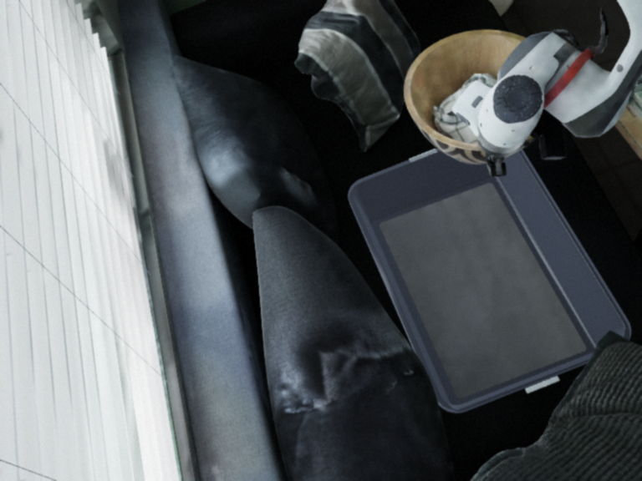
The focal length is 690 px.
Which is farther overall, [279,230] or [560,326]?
[560,326]

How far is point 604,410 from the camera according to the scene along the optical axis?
1167 millimetres

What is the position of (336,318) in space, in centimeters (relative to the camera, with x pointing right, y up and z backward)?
(2.8, -14.0, -123.9)

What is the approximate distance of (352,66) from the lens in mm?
1571

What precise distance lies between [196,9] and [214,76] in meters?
0.355

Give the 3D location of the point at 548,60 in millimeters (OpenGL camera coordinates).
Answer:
(333, 263, -1013)

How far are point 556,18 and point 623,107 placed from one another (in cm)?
165.9

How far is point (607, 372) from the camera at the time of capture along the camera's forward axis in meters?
1.223

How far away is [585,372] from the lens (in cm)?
126.1

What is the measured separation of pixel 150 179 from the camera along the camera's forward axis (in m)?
1.441

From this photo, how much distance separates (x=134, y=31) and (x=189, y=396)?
911 millimetres

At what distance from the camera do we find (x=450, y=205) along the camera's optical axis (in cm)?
168.9

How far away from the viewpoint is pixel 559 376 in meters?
1.464

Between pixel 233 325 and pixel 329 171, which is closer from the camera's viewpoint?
pixel 233 325

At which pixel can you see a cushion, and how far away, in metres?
(244, 116), 1.519 metres

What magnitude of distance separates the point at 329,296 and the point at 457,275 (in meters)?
0.450

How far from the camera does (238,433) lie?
1163 mm

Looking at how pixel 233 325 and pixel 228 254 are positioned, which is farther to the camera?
pixel 228 254
